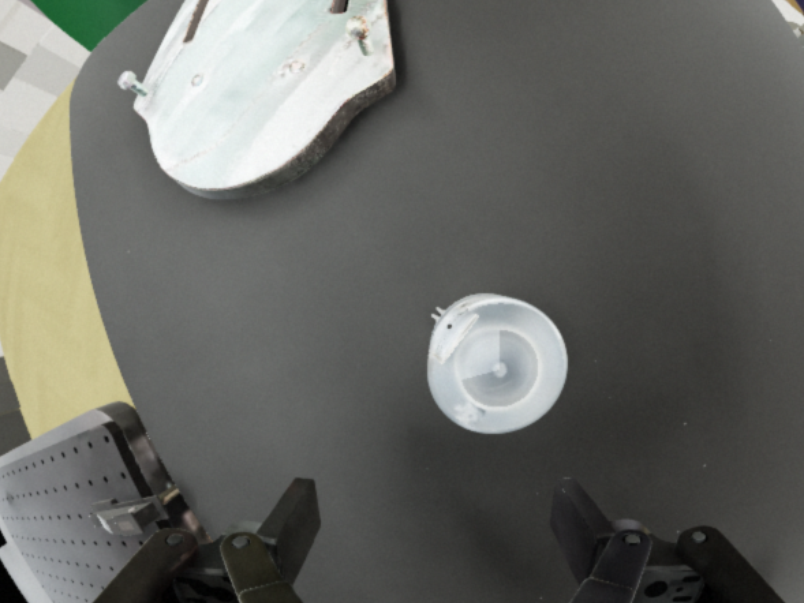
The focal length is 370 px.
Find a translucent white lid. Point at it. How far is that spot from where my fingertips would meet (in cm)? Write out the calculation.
Where the fingertips would meet: at (435, 491), depth ≈ 12.9 cm
Translucent white lid: at (512, 384), depth ≈ 14.7 cm
Forward = object depth − fingertip depth = 14.7 − 12.9 = 1.8 cm
Right of the fingertips ≈ 3.1 cm
Down from the fingertips ≈ -3.9 cm
Distance = √(forward² + right² + down²) = √(1.8² + 3.1² + (-3.9)²) = 5.3 cm
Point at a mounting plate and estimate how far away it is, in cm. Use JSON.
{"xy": [246, 126], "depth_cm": 17.2}
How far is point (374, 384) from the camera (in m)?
0.199
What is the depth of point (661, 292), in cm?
19.3
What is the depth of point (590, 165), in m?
0.191
